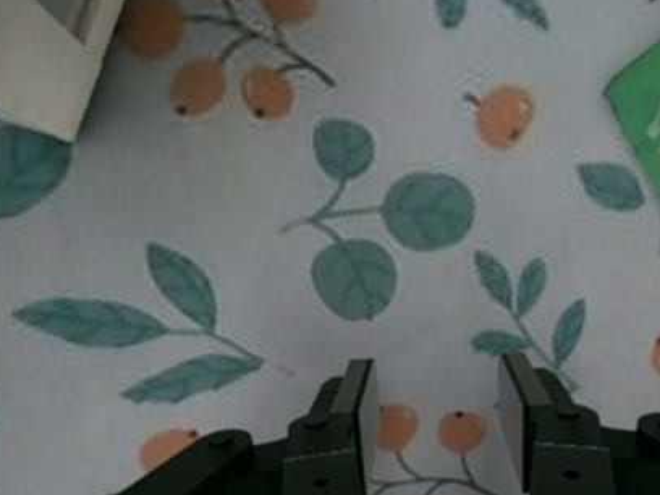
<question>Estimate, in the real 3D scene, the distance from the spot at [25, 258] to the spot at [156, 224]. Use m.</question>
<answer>approx. 0.043 m</answer>
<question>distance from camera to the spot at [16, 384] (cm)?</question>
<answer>approx. 20.4 cm</answer>
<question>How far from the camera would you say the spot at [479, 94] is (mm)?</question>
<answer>approx. 214 mm</answer>
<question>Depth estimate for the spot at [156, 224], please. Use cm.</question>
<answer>approx. 20.7 cm</answer>
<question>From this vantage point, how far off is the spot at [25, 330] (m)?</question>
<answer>approx. 0.204 m</answer>
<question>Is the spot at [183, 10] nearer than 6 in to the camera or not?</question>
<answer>no</answer>
